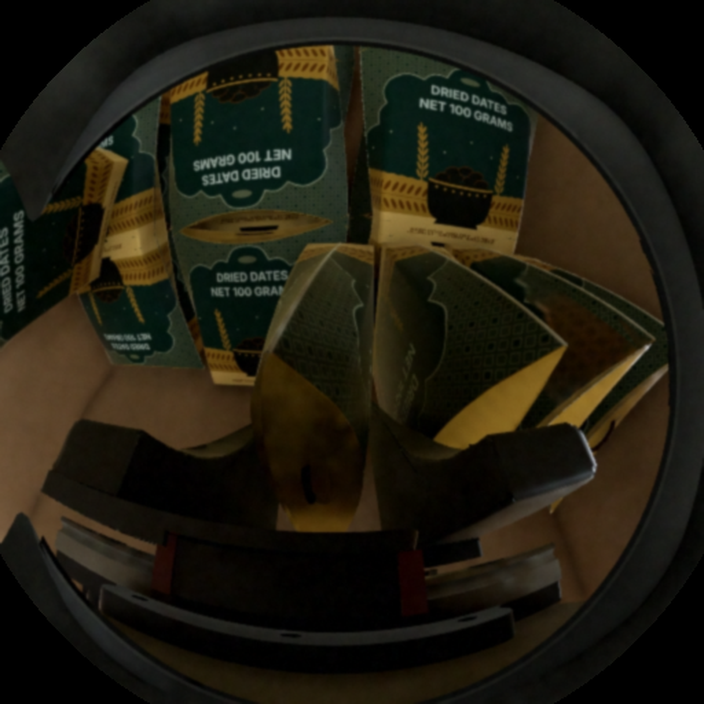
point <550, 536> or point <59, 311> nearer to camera Point <550, 536>.
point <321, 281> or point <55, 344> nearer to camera Point <321, 281>.
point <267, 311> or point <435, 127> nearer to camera Point <435, 127>.
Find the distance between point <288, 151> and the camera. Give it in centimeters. Approximately 14.0 cm.
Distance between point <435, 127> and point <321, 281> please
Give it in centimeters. Approximately 14.3 cm.
